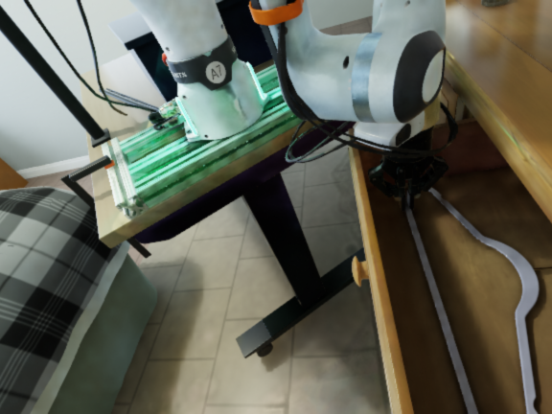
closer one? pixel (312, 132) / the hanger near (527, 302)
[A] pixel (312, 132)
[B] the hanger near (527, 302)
B
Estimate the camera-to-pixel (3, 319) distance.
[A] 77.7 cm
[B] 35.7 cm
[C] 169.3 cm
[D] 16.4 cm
A
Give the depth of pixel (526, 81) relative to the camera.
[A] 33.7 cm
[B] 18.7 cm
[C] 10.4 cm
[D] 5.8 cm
A
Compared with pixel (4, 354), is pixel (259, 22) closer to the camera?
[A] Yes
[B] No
A
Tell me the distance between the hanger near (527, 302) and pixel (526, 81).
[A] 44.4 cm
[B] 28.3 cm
B
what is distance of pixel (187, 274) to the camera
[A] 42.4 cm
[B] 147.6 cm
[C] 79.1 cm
B
